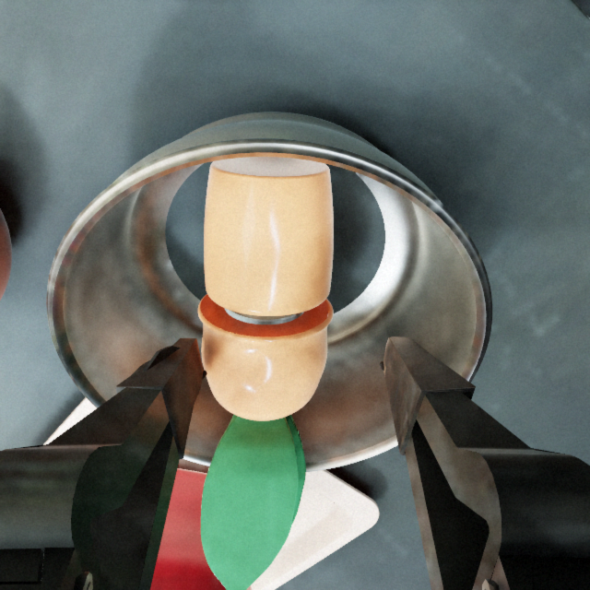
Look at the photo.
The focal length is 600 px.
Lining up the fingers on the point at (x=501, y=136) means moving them 0.061 m right and 0.055 m up.
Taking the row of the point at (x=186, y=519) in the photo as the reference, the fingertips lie above it.
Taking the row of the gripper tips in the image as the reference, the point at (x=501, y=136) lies above it.
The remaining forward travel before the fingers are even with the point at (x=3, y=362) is 0.051 m.
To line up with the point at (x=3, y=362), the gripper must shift left.
